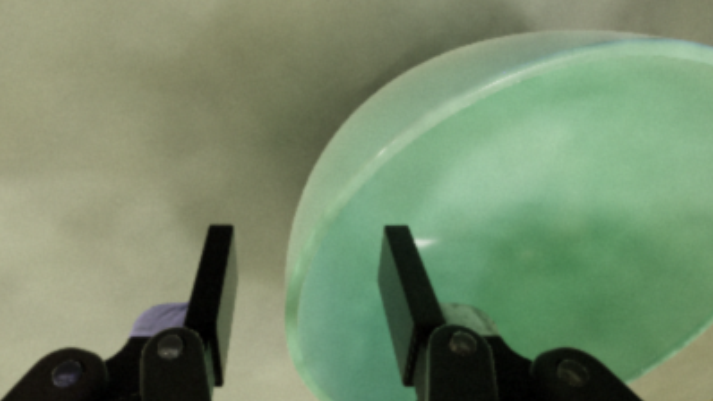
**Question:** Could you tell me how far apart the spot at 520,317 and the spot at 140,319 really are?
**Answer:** around 16.4 cm

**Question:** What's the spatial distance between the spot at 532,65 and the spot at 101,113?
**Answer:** around 13.6 cm

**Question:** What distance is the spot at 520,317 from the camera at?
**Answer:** around 20.8 cm

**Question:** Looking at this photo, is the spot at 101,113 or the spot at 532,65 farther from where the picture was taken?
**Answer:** the spot at 101,113

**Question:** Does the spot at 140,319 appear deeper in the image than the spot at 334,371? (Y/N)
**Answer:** N

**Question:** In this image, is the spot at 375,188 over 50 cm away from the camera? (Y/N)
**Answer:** N

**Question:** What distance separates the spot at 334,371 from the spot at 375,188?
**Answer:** around 7.3 cm

